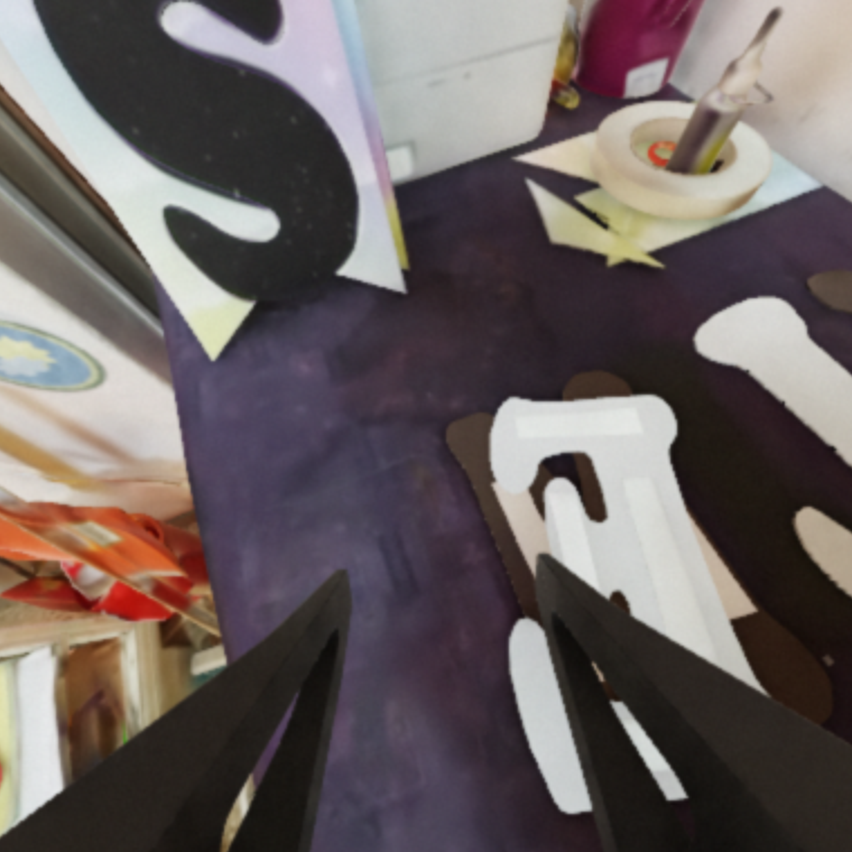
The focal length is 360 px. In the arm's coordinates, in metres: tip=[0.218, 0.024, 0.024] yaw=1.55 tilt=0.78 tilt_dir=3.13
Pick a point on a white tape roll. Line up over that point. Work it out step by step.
White tape roll: at (635, 176)
Spot straight below the gripper: (444, 577)
Error right in the image: about 0.168 m
Error up in the image: about 0.285 m
Image right, in the arm's axes = (cos(yaw), sin(yaw)) = (cos(1.55), sin(1.55)) = (0.021, 1.000)
Image up, in the arm's axes = (-sin(yaw), cos(yaw)) = (-1.000, 0.021)
Move = error right * image right + error up * image up = 0.168 * (0.021, 1.000) + 0.285 * (-1.000, 0.021) = (-0.281, 0.174) m
New position = tip + move = (0.218, 0.024) + (-0.281, 0.174) = (-0.063, 0.198) m
Length of the move = sqrt((-0.281)^2 + 0.174^2) = 0.331 m
Lined up already (within 0.02 m)? 0.331 >= 0.02, so no
